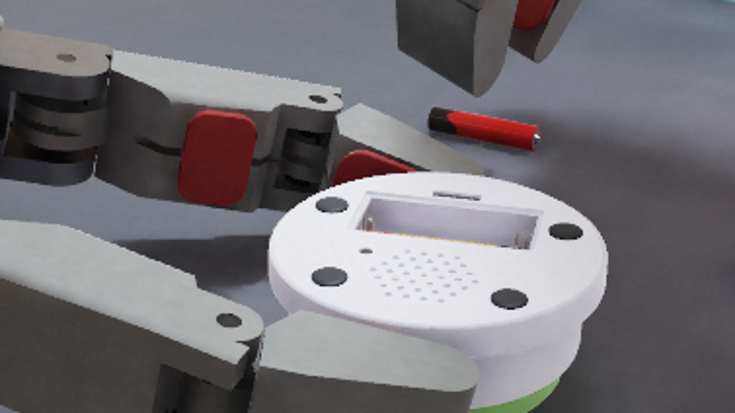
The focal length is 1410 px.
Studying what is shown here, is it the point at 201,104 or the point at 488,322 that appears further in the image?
the point at 201,104

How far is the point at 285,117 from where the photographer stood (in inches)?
17.07

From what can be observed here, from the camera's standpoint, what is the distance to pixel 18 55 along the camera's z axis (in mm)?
419

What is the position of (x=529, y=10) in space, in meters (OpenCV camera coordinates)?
(0.060, -0.073, 0.520)

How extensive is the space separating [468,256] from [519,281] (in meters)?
0.02

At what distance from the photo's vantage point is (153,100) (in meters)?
0.42

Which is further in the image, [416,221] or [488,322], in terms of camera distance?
[416,221]

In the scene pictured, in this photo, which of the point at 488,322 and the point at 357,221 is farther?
the point at 357,221

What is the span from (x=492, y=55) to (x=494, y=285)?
15.7cm

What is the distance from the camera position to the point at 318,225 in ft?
1.25

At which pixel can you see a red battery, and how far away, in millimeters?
[511,135], 532 millimeters

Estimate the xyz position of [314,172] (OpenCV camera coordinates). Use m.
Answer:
(-0.016, -0.011, 0.443)

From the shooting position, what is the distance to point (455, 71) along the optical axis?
49.4 centimetres

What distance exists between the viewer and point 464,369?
32.6 centimetres

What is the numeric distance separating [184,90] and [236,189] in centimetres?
3.5

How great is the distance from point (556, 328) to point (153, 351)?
0.10 metres

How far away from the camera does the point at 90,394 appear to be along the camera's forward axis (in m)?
0.32

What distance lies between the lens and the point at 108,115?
0.43 metres
